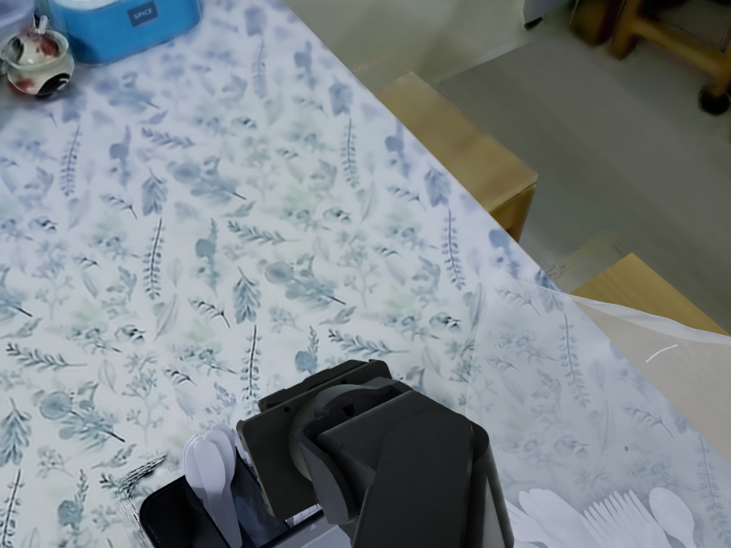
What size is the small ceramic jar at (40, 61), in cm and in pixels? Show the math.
True size ≈ 8.0 cm
Edge pixels: (15, 85), (66, 38)
Size in the image = √((66 − 15)² + (85 − 38)²) = 69 px
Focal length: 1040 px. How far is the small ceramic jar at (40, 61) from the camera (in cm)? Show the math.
Depth = focal length × true size / size in the image = 1040 × 8.0 / 69 = 120.6 cm
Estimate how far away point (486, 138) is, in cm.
161.2
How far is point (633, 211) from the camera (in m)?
2.144
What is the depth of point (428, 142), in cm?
160.2
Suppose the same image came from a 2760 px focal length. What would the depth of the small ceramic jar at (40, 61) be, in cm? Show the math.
Depth = focal length × true size / size in the image = 2760 × 8.0 / 69 = 320.0 cm
